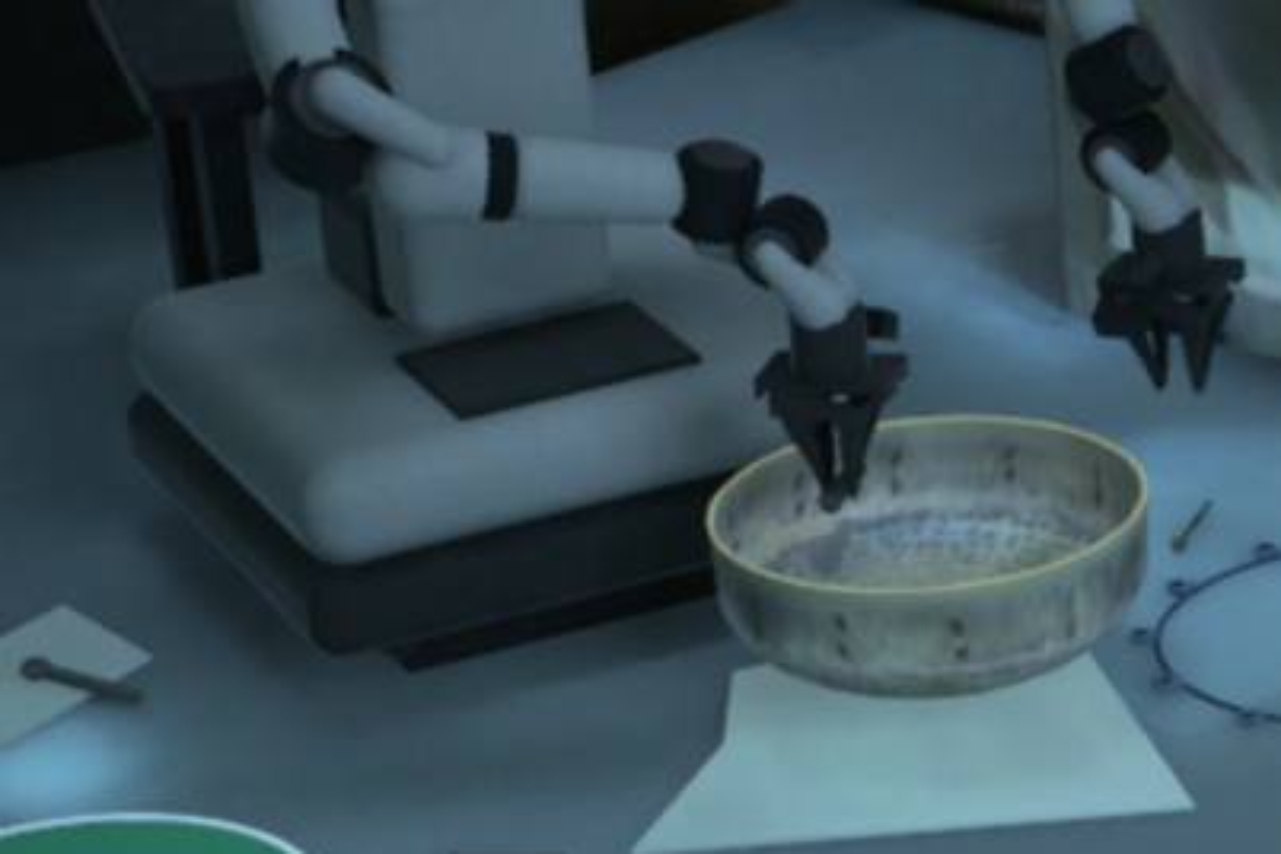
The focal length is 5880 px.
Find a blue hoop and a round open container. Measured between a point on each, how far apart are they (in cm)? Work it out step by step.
Blue hoop: at (1167, 683), depth ≈ 438.5 cm
Round open container: at (1024, 552), depth ≈ 451.1 cm
Offset across the image ≈ 14.6 cm
Depth offset = 451.1 - 438.5 = 12.6 cm
Total distance = √(offset across the image² + depth offset²) = √(14.6² + 12.6²) = 19.3 cm
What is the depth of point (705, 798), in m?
4.27
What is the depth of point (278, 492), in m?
4.42
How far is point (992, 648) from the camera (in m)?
4.25
